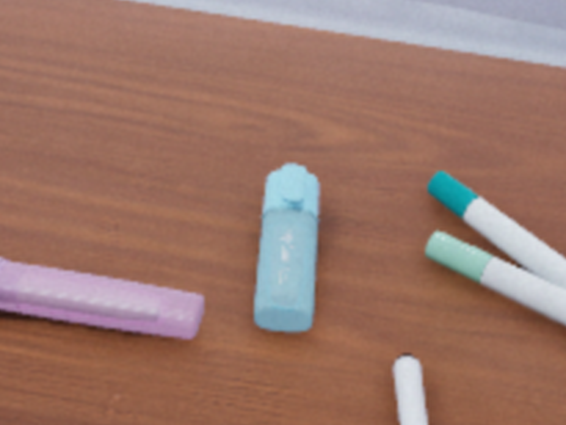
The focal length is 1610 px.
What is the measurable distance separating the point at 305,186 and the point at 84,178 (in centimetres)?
10.5

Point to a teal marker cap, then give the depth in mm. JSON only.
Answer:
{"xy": [443, 180], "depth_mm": 736}

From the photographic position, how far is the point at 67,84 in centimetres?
82.5

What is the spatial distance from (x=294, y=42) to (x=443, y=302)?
290 mm

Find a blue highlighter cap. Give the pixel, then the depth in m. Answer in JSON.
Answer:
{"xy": [280, 194], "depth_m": 0.695}

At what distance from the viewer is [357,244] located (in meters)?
0.695

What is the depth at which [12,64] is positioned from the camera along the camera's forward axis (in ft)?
2.762

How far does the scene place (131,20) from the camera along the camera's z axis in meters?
0.916

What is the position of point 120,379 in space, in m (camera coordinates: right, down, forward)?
(-0.059, 0.060, 0.584)

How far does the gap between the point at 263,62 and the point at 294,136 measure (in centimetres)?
9.8

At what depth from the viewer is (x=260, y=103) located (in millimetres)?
825

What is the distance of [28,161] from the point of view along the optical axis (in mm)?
740

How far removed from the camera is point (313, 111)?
0.821 meters

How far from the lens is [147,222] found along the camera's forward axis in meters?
0.696

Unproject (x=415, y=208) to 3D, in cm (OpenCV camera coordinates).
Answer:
(6.0, -0.2, 73.1)
